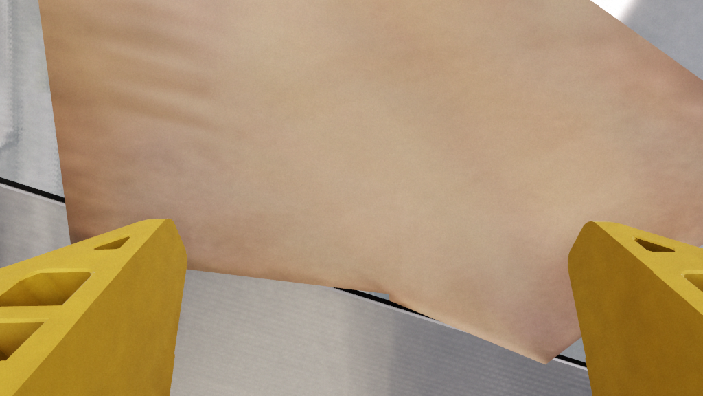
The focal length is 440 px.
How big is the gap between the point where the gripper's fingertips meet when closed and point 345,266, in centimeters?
5.4

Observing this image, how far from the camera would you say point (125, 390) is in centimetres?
7.1

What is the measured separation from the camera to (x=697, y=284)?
7.3 centimetres

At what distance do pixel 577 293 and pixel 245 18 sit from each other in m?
0.101

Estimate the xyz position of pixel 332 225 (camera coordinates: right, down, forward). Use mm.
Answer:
(-6, 9, 139)

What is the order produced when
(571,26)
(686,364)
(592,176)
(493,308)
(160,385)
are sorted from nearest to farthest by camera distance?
(686,364)
(160,385)
(571,26)
(592,176)
(493,308)

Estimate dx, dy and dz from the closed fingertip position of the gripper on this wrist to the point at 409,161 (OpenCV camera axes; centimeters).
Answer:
(1.1, -2.0, 3.0)

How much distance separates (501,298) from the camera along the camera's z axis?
15.2 cm

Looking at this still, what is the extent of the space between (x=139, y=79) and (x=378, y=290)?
0.099 meters

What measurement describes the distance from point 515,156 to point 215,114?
85mm

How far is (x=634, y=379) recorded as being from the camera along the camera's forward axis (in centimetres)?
7.5

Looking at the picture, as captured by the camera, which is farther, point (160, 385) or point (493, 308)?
point (493, 308)

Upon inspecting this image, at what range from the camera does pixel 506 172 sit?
127 millimetres

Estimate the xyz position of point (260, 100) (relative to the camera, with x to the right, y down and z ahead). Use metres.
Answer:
(-0.025, -0.027, 0.119)

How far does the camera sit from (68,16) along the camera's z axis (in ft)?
0.360

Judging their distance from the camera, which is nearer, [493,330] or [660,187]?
[660,187]

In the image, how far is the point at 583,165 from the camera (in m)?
0.124

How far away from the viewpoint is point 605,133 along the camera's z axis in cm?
11.9

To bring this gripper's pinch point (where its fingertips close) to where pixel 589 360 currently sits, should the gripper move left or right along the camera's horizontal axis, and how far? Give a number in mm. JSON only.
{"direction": "right", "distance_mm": 43}

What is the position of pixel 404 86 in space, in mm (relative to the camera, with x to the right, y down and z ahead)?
(14, -29, 115)

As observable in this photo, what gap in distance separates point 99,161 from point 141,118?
2.2 cm

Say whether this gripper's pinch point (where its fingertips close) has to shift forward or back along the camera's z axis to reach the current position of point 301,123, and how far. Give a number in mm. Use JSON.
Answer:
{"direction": "forward", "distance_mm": 25}

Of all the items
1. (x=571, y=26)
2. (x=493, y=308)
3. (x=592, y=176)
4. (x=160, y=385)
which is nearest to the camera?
(x=160, y=385)

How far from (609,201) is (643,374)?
0.070 meters

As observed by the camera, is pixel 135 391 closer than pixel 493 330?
Yes

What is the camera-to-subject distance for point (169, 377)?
88mm

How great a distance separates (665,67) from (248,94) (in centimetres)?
10.7
